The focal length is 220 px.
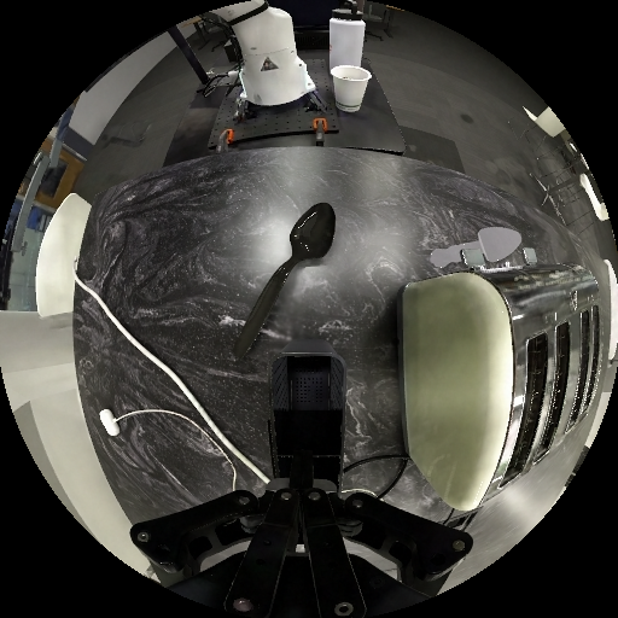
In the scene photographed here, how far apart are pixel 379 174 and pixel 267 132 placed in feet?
0.938

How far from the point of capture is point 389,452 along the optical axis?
10.25 inches

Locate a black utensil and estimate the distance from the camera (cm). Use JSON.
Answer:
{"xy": [309, 226], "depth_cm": 26.3}

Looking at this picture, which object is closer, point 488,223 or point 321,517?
point 321,517

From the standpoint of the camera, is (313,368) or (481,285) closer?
(481,285)

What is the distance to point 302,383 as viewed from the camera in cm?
25.8

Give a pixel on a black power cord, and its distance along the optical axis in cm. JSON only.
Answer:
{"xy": [401, 472], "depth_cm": 24.8}

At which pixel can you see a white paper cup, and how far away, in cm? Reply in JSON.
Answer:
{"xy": [355, 87], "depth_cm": 28.2}

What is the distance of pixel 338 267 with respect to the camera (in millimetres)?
271

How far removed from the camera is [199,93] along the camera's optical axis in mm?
400

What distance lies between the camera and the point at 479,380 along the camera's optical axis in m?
0.112

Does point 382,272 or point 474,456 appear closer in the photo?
point 474,456

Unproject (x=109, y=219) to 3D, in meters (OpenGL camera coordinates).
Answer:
(-0.431, 0.194, -0.296)

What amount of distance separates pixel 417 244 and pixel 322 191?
152 millimetres

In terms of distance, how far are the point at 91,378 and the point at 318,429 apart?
503 mm

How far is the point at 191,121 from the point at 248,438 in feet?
2.585

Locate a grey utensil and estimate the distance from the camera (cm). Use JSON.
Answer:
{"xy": [497, 248], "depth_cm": 25.6}

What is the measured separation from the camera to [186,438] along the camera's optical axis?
0.900ft

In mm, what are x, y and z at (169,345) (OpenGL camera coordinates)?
(-212, -56, -279)

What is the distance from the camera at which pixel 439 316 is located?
161 millimetres

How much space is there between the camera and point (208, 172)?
28.5cm
